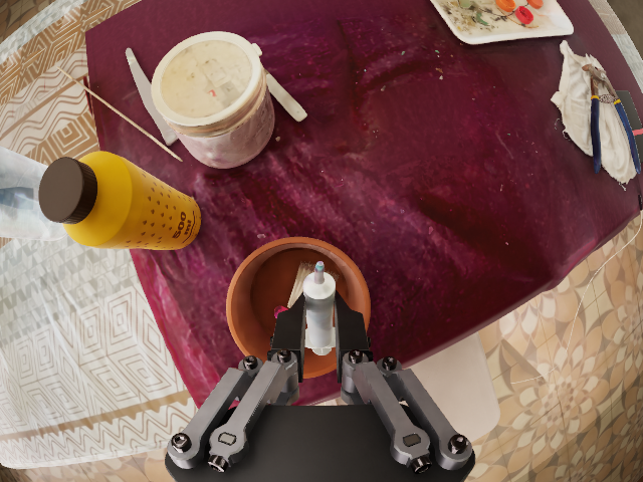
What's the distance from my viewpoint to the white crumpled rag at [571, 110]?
15.2 in
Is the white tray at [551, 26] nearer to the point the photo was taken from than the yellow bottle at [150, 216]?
no
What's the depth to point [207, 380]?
13.6 in
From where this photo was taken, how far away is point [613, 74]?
16.0 in
